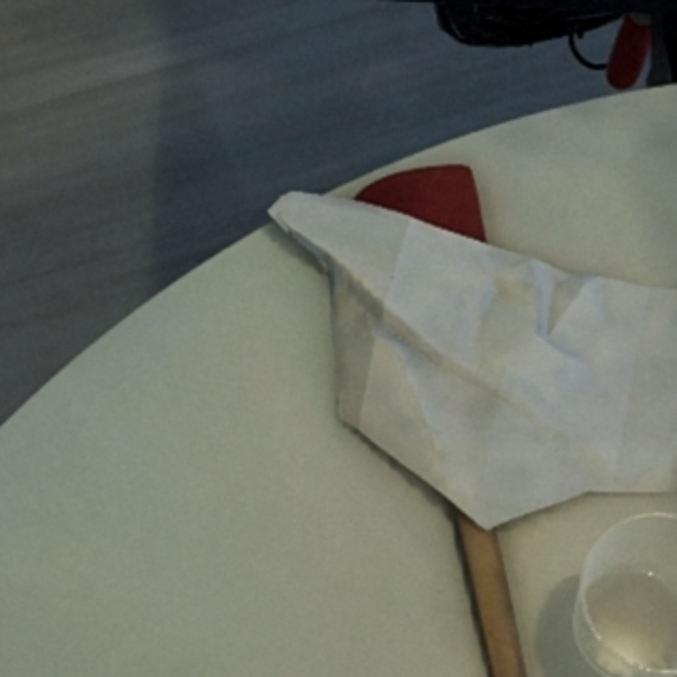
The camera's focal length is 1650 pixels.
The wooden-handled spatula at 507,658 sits 72 cm from the camera.
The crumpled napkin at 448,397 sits 76 cm from the camera.
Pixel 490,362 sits 76 cm from the camera.
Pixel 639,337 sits 79 cm from the camera.
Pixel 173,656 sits 72 cm from the camera.
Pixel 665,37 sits 92 cm from the camera.
